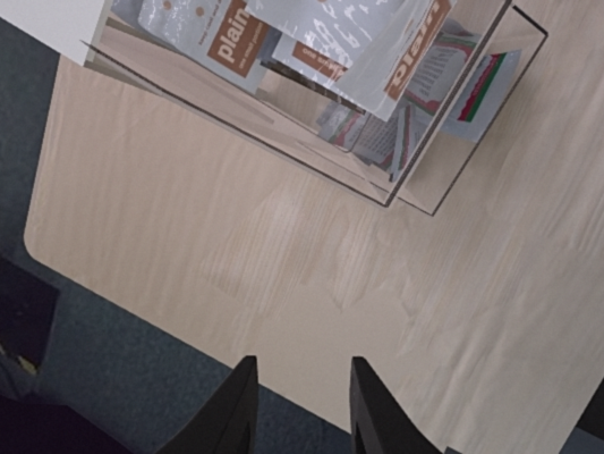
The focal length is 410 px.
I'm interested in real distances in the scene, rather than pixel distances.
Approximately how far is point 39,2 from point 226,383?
138 millimetres

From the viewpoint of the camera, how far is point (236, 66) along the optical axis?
0.239 m

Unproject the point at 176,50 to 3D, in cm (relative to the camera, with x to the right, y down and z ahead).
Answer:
(-7.3, -10.3, 24.4)

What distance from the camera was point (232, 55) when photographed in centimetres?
23.5

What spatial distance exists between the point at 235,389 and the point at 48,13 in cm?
13.6

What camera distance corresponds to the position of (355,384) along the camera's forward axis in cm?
9.3

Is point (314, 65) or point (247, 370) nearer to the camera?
point (247, 370)

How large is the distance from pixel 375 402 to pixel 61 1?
0.497 ft

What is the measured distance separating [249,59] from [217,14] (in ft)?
0.097

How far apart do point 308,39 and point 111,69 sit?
90 mm

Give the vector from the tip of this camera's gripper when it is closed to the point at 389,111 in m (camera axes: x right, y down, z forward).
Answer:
(0.041, -0.092, 0.087)

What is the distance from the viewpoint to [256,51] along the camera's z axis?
9.49 inches

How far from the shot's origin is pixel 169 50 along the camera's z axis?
0.250 metres

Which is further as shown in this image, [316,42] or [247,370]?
[316,42]

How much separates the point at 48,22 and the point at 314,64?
0.109m

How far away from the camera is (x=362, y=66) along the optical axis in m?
0.150

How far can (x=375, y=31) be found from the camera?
181 millimetres

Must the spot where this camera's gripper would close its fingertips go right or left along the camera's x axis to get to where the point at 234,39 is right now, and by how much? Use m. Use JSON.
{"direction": "left", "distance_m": 0.038}

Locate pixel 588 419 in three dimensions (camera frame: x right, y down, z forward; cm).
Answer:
(53.5, 35.8, 74.6)

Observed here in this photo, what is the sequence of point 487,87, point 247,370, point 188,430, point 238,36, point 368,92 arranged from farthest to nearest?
1. point 487,87
2. point 238,36
3. point 368,92
4. point 247,370
5. point 188,430

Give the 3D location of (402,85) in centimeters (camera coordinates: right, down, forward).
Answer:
(4.7, -6.5, 18.8)

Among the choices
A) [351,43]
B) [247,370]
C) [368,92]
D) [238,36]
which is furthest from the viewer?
[238,36]

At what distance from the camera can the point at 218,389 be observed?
0.084 m

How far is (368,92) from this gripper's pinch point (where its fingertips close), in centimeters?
11.3

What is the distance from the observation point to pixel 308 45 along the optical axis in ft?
0.634

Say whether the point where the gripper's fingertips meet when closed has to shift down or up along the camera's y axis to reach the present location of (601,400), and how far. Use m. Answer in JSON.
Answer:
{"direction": "down", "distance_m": 0.280}
